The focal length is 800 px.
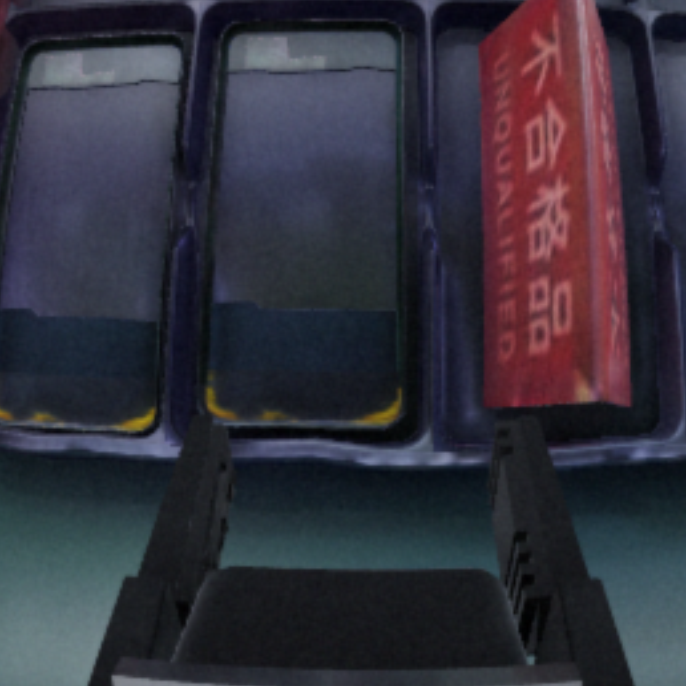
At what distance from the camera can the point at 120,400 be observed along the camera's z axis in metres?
0.298

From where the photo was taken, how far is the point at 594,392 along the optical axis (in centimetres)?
22.7

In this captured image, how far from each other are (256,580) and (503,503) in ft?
0.237

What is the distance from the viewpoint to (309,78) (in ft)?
1.037

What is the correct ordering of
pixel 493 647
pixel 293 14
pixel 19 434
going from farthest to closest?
pixel 293 14, pixel 19 434, pixel 493 647

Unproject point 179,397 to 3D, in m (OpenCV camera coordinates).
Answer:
(-0.061, 0.021, 0.291)

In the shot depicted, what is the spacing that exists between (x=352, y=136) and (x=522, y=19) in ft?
0.270

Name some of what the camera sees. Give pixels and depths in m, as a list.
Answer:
- red tent sign (557, 264): 0.250 m

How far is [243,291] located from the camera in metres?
0.304

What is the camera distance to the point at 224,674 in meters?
0.044

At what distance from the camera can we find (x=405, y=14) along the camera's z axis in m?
0.311

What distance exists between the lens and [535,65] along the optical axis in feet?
0.876

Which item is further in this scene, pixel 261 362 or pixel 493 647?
pixel 261 362

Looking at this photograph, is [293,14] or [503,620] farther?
[293,14]

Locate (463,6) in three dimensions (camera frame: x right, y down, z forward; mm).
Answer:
(49, -137, 304)

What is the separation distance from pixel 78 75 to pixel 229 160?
81mm

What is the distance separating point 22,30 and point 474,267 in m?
0.225

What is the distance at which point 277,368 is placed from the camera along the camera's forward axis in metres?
0.298
